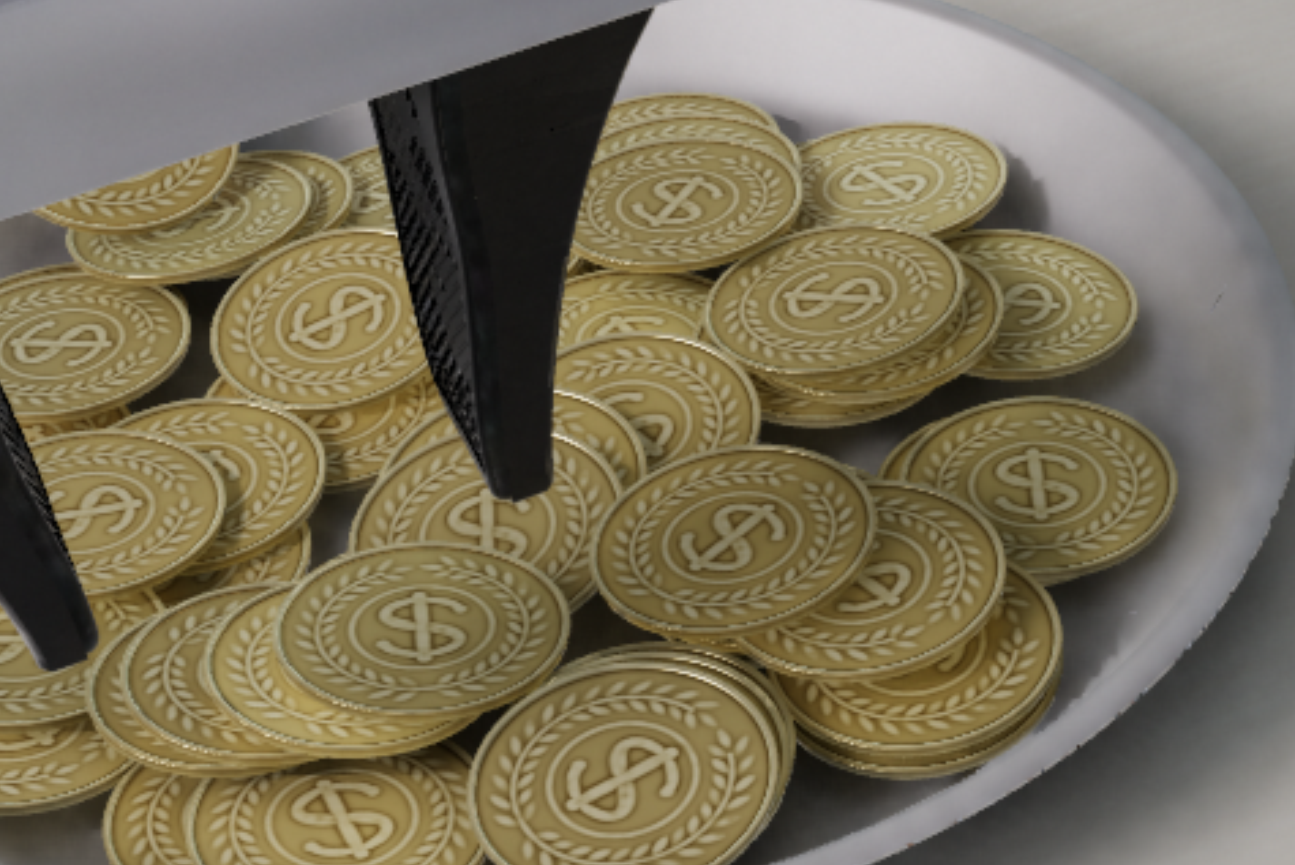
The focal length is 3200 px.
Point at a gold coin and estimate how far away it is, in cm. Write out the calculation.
Pixel: (612, 779)
Opposite edges: (468, 816), (776, 748)
Apparent span = √((776 - 468)² + (816 - 748)²) = 315 px
Physical span ≈ 3.4 cm
Distance from the camera = focal length · physical span / apparent span = 3200 · 3.4 / 315 = 34.5 cm
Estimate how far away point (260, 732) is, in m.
0.356
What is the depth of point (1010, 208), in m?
0.444
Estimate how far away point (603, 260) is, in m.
0.424
